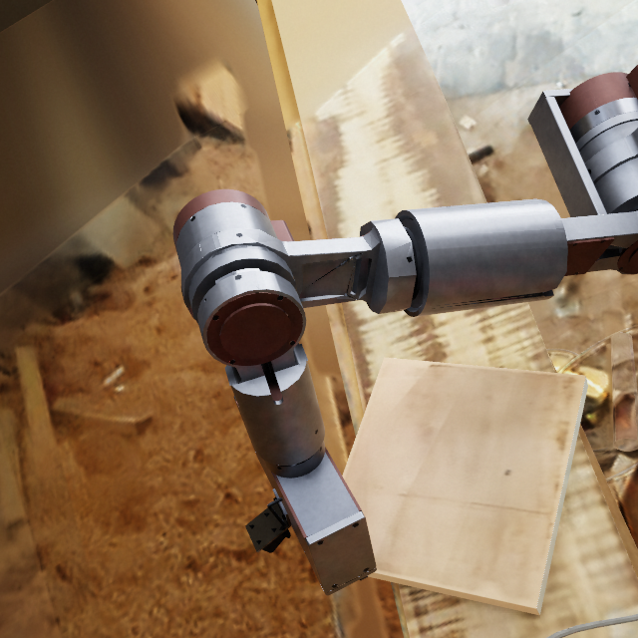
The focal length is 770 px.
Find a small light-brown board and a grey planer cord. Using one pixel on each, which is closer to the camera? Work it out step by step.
Small light-brown board: at (458, 510), depth ≈ 67.3 cm
Grey planer cord: at (607, 623), depth ≈ 56.8 cm
Depths: 56.8 < 67.3
Closer: grey planer cord
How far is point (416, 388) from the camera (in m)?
0.757
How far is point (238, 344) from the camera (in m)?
0.461
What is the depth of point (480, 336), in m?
0.788
